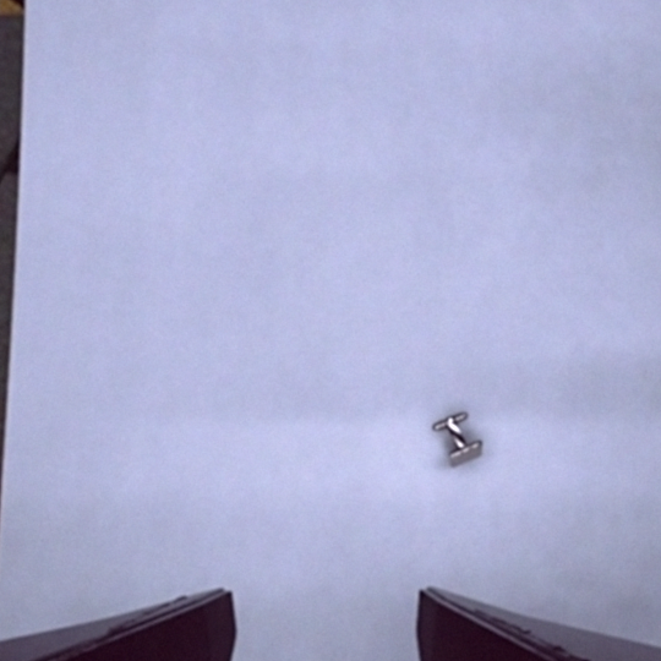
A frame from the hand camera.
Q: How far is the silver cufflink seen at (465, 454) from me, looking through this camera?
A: 7.6 inches.
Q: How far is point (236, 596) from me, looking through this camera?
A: 7.9 inches.
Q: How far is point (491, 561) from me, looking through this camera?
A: 7.7 inches.
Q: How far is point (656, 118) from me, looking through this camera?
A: 8.6 inches.
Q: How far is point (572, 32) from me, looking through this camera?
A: 8.9 inches.
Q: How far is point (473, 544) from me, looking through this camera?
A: 7.8 inches.
